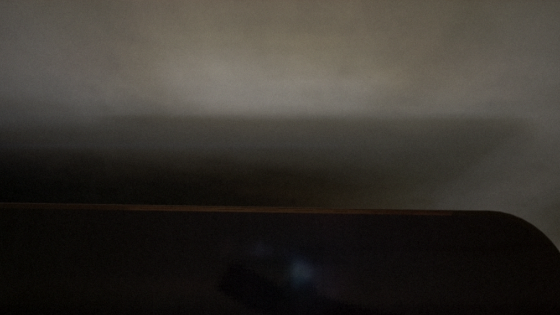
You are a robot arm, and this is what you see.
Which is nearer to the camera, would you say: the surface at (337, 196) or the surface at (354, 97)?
surface at (354, 97)
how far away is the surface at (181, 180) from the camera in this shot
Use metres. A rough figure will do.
0.29
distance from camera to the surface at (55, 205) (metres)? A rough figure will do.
0.18
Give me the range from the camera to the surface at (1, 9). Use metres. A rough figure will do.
0.14
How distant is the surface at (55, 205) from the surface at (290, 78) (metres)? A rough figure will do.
0.09
